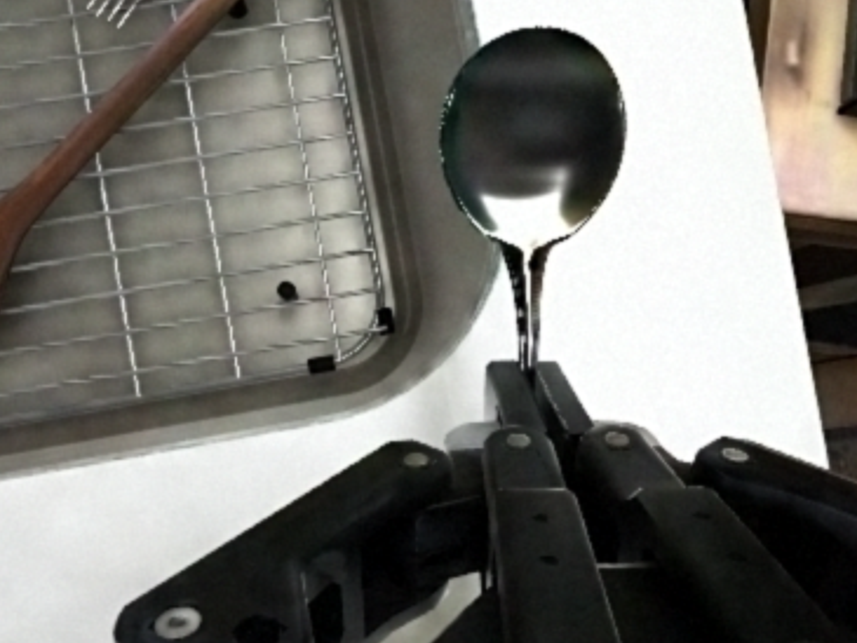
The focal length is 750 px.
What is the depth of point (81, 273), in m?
0.47
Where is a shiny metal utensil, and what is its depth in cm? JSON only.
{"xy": [548, 83], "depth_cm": 15.5}
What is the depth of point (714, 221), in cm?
23.8
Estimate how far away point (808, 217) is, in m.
0.45
